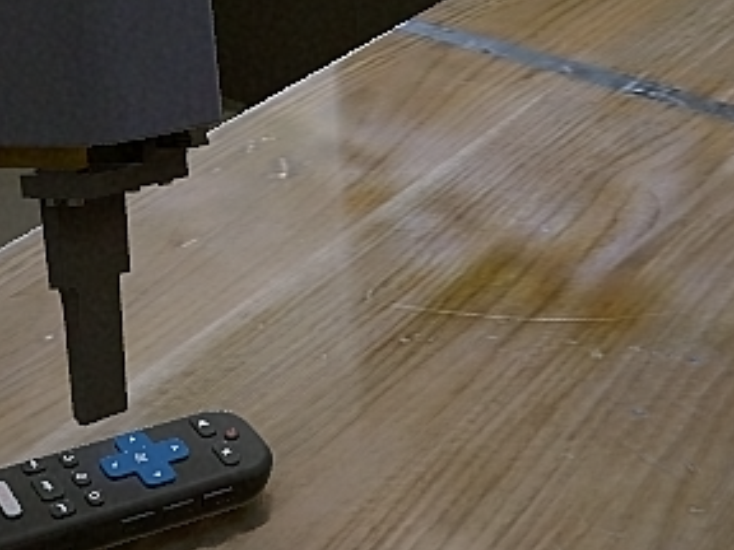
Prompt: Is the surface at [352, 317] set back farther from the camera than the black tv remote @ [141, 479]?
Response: yes

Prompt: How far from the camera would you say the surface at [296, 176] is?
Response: Estimated at 30.2 in.

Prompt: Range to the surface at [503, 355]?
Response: The depth is 25.3 in.

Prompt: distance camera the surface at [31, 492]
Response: Roughly 20.6 in.

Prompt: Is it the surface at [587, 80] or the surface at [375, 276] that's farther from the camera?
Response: The surface at [587, 80] is more distant.

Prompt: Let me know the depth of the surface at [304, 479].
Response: Looks like 22.4 in.

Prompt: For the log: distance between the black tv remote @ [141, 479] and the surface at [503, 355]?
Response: About 6.7 in, straight-line.

